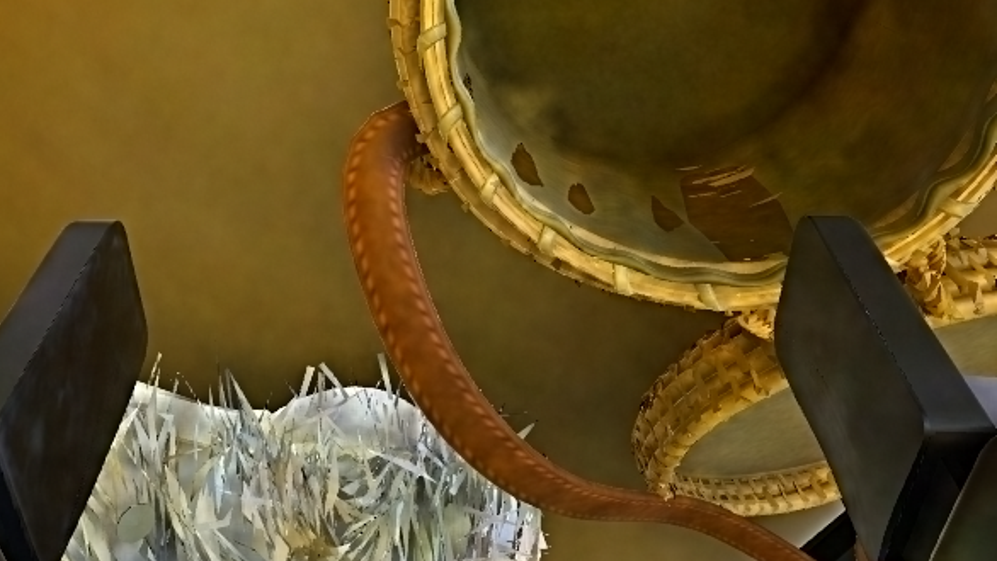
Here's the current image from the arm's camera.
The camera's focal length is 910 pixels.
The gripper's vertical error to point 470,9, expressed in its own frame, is 2 cm down.
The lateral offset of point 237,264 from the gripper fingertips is 8 cm to the left.
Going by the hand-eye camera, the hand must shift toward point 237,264 down.
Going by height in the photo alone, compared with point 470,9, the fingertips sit lower.
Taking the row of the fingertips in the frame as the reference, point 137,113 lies above it.
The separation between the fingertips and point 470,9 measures 15 cm.
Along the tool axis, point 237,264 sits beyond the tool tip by 14 cm.
